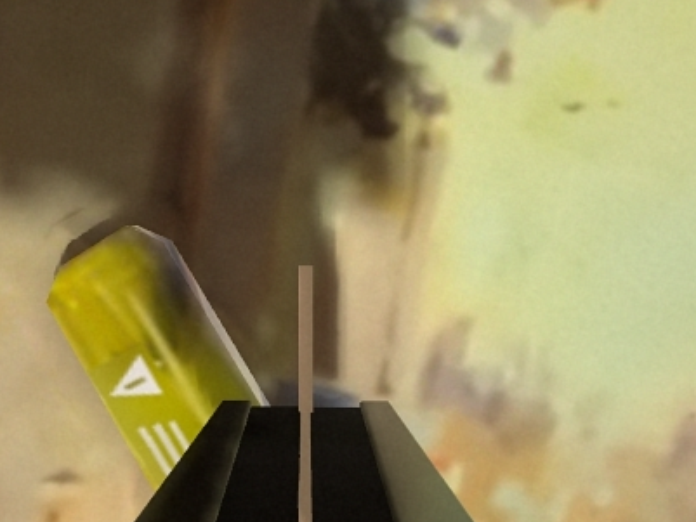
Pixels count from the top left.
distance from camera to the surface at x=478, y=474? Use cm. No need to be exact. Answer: 13
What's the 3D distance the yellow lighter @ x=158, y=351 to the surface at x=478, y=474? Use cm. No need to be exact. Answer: 7
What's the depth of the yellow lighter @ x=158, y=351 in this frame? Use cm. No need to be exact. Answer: 12
